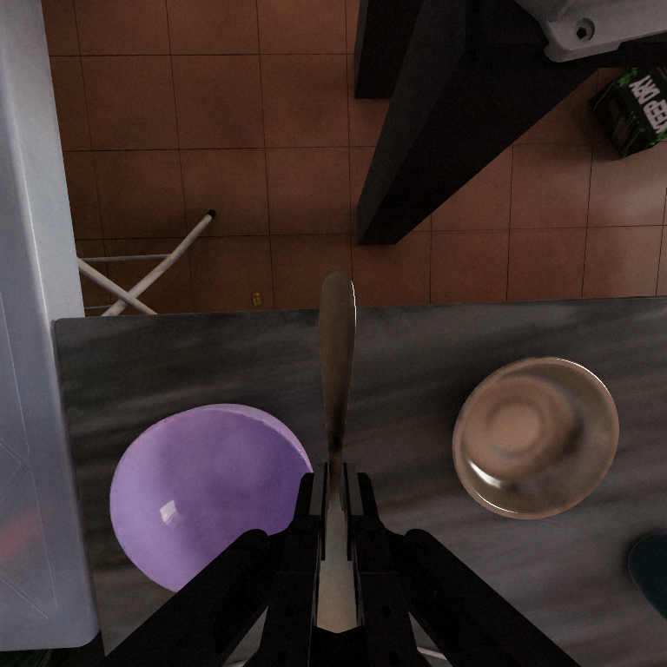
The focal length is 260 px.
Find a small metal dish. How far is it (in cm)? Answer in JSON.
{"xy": [518, 424], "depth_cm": 25.9}
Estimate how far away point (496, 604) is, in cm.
7.6
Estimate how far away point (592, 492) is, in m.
0.27
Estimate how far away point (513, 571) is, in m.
0.28
